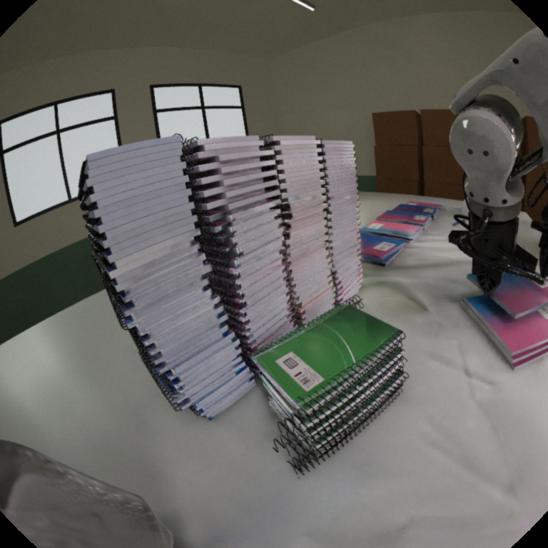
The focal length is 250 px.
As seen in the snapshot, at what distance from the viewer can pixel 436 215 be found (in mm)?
917

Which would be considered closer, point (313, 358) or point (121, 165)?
point (121, 165)

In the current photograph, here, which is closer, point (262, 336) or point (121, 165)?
point (121, 165)

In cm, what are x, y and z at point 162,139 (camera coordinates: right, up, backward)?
(-8.9, 10.7, -16.5)

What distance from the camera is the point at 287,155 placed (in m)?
0.276

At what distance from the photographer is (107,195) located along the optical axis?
147mm

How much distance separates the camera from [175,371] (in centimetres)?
22.0

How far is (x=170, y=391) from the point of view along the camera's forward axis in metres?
0.237

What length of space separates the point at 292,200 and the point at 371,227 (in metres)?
0.602

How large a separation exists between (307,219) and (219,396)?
25.0 centimetres

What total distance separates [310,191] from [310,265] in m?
0.104

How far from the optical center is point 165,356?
0.697 feet

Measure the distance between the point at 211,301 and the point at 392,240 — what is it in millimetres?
619

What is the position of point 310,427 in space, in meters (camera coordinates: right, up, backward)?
(0.032, -0.133, -0.186)

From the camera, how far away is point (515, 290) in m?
0.292

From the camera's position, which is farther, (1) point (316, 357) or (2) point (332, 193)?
(2) point (332, 193)

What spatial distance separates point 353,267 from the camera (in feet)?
1.465

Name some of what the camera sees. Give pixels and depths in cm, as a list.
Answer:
- bound notebook (322,357): 21.9 cm
